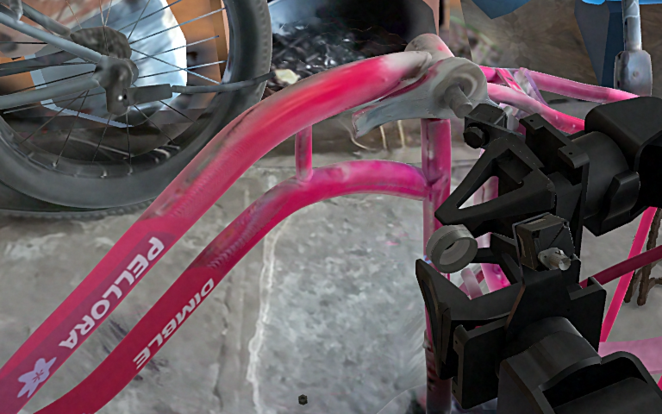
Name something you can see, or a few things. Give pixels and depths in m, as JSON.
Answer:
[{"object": "grey crank axle", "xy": [453, 92], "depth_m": 1.004}, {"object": "grey bicycle", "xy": [153, 170], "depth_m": 1.823}]

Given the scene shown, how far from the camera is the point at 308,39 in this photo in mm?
2061

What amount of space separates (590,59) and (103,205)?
881 millimetres

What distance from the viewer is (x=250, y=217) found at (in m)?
1.060

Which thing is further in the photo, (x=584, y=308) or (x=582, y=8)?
(x=582, y=8)

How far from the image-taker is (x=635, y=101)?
887mm

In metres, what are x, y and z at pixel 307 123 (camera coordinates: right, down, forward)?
(-0.020, -0.070, 1.014)

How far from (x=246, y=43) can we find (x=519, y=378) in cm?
114.1

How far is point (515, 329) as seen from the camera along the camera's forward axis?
2.382ft

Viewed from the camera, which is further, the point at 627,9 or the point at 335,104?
the point at 627,9

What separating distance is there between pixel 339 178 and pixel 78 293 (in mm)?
252

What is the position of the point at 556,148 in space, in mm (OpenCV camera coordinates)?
(159, -41, 842)

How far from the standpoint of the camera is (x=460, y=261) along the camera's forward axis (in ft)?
2.750

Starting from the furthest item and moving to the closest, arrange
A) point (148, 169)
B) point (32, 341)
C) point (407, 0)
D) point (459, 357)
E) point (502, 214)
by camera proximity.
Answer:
point (407, 0), point (148, 169), point (32, 341), point (502, 214), point (459, 357)

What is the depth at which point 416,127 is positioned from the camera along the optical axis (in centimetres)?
191.9

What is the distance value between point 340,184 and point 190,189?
137 mm

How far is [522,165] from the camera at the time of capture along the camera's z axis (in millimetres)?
840

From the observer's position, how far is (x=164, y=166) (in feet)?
5.986
